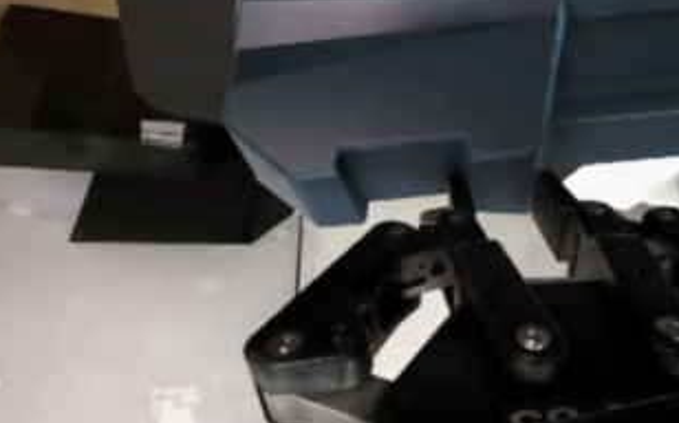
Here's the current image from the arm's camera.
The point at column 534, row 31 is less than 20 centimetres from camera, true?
yes

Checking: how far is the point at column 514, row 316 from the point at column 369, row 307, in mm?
41 millimetres

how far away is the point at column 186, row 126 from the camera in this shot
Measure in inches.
48.7 inches

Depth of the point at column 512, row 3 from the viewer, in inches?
5.9 inches

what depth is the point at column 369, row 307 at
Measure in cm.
10.5 centimetres

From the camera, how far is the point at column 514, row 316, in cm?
7.2 centimetres

